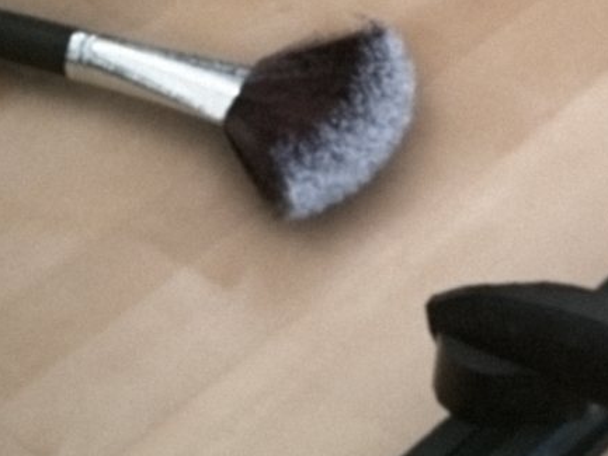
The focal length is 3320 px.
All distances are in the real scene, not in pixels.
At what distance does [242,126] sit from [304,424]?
76 millimetres

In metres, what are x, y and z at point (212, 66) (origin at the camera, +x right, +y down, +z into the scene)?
(-0.020, -0.035, 0.719)

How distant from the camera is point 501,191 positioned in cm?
71.5

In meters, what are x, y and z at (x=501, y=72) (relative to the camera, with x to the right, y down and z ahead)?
(0.045, -0.035, 0.746)

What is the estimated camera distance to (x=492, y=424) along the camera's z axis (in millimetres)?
631

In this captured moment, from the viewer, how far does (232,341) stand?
0.675 meters

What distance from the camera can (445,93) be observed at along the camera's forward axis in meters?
0.740

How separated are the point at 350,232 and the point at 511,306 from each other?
0.088m

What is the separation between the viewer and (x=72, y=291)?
26.89 inches

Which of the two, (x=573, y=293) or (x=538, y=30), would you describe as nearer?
(x=573, y=293)

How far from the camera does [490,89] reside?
0.742m

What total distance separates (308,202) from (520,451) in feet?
0.288

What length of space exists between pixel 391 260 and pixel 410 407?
4.4 centimetres

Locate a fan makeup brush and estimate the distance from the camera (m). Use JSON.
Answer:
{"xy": [275, 121], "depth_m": 0.701}

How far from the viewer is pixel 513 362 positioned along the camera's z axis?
62.5 centimetres

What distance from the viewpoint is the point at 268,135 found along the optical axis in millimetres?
698
